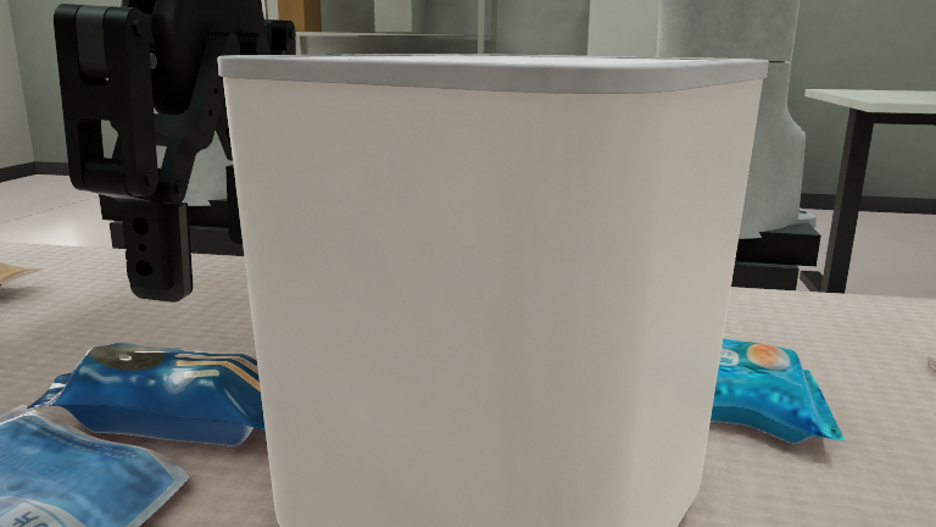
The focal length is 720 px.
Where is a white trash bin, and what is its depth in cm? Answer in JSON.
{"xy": [474, 384], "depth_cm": 18.1}
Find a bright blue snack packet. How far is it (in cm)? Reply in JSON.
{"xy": [752, 387], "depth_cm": 32.9}
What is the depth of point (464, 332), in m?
0.18
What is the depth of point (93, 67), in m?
0.22
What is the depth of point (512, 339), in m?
0.17
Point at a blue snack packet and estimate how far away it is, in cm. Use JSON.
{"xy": [131, 395], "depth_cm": 31.0}
